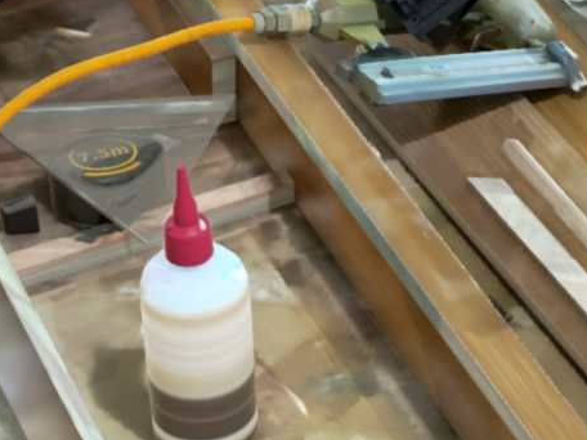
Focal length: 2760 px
measured depth of the orange air hose at (7, 110): 2.03 m
the olive green nail gun at (319, 13) observed depth: 2.20 m
the point at (27, 178) distance to camera: 2.26 m
camera depth of the clear triangular panel at (65, 129): 2.20 m
extra camera distance the point at (72, 8) compared to the point at (152, 282): 0.56 m
distance between the pale wood strip at (536, 237) and the clear triangular panel at (65, 129): 0.39 m
the point at (554, 90) observed depth: 2.28 m
measured distance the orange air hose at (7, 110) to the olive green nail gun at (319, 13): 0.30 m
